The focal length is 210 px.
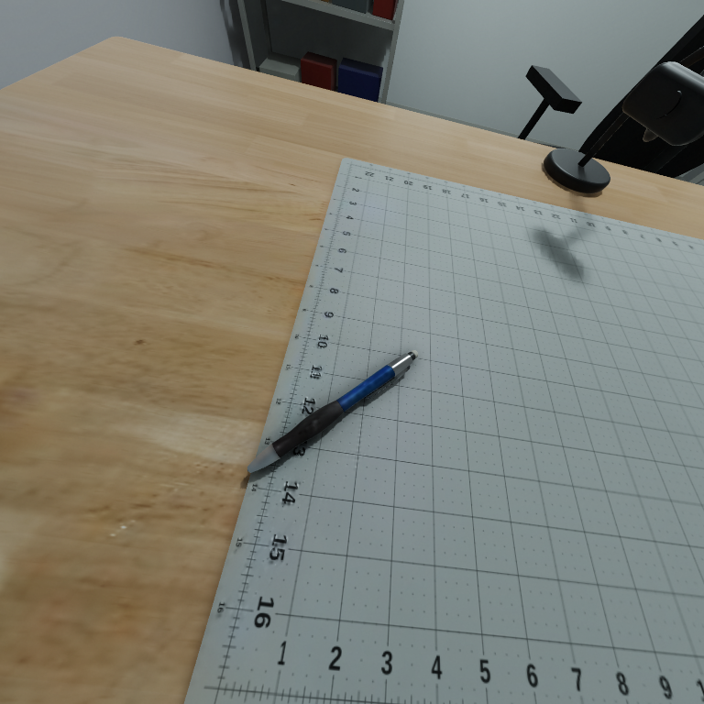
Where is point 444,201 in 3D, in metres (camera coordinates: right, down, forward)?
(0.115, -0.188, 0.260)

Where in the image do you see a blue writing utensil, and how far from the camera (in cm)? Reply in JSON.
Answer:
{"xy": [368, 386], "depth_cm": 14.4}

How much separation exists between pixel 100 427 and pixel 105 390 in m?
0.024

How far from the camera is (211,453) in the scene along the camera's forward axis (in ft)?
0.424

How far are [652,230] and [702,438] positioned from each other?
0.303 m

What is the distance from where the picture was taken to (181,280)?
0.174 meters

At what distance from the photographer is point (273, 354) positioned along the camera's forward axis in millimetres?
159

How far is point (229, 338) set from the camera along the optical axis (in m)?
0.160

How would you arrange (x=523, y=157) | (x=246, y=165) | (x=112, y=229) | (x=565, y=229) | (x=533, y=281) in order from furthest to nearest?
(x=523, y=157) → (x=565, y=229) → (x=246, y=165) → (x=533, y=281) → (x=112, y=229)

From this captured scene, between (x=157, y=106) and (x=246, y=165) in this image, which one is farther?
(x=157, y=106)

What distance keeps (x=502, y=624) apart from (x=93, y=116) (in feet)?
1.924

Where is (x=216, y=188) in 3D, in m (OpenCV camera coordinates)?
(-0.144, -0.175, 0.223)

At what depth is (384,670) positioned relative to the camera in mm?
101

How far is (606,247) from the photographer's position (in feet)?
0.866

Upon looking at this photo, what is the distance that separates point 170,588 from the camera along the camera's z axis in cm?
10.5

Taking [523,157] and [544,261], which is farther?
[523,157]

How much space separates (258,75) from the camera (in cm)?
33.8

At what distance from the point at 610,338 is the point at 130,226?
464mm
